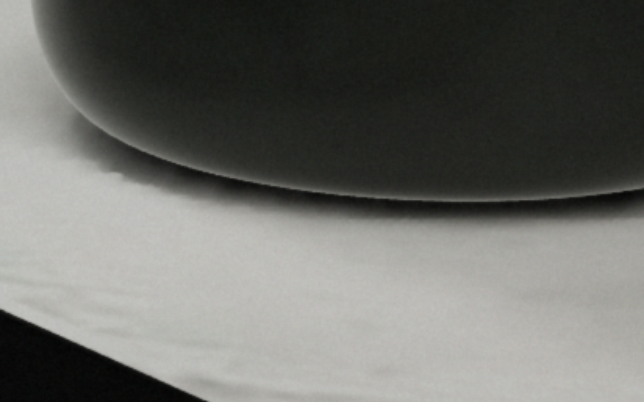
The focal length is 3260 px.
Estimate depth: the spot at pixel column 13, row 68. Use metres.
~0.51 metres
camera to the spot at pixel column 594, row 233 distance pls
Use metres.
~0.43 metres
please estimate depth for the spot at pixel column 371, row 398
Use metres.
~0.36 metres
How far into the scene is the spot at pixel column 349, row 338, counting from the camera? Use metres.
~0.38 metres
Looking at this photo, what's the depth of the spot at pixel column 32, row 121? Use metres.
~0.48 metres
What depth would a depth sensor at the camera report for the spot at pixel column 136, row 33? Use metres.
~0.44 metres
